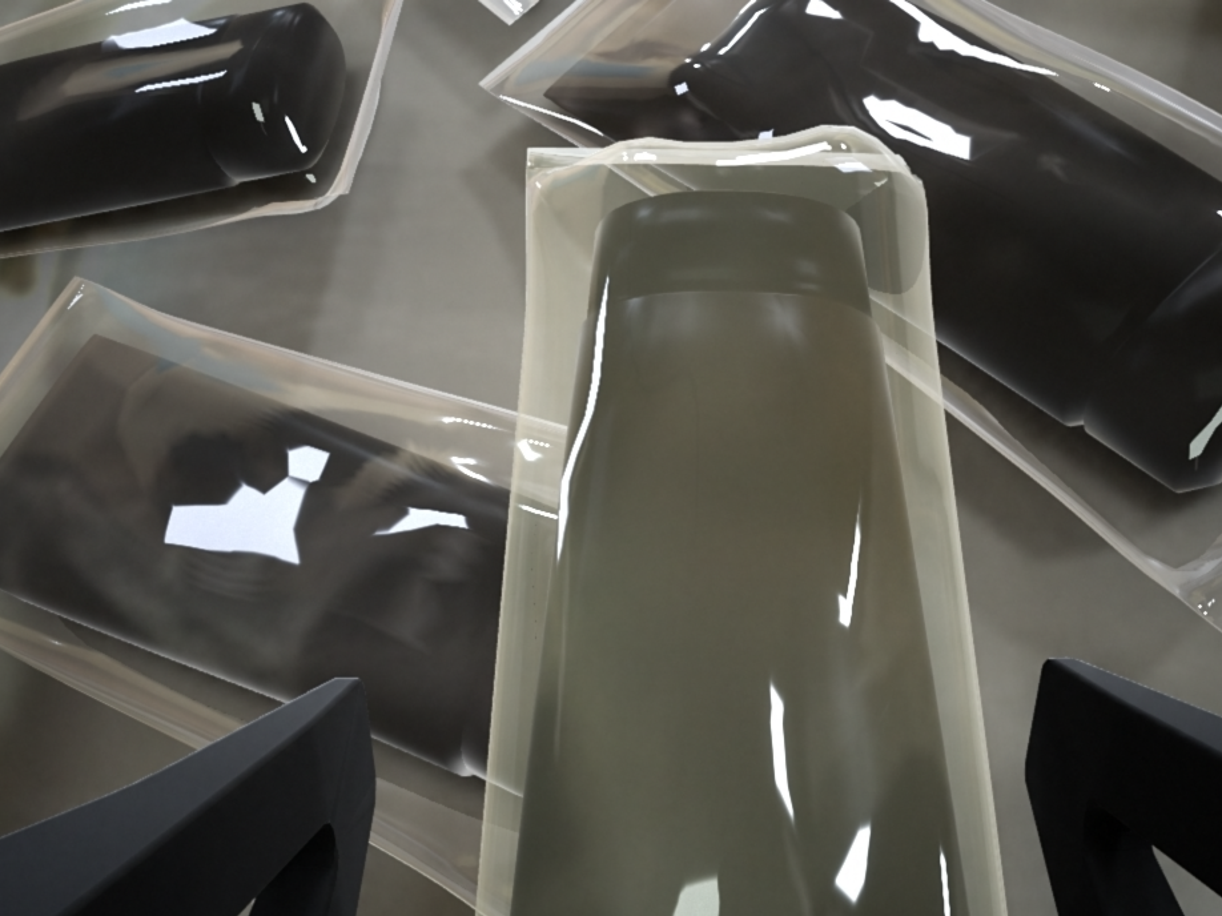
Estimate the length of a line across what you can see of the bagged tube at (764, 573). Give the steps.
Physical size ~ 5.1 cm
Edge pixels: (503, 573), (963, 573)
Size in pixels = 963 - 503 = 460 px
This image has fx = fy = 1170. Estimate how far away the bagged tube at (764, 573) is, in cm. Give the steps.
Depth = focal length * physical size / size in pixels = 1170 * 5.1 / 460 = 13.0 cm
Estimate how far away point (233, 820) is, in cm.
7.9
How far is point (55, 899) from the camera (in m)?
0.060
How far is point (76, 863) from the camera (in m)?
0.065
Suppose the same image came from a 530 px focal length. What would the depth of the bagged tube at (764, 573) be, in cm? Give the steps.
Depth = focal length * physical size / size in pixels = 530 * 5.1 / 460 = 5.9 cm
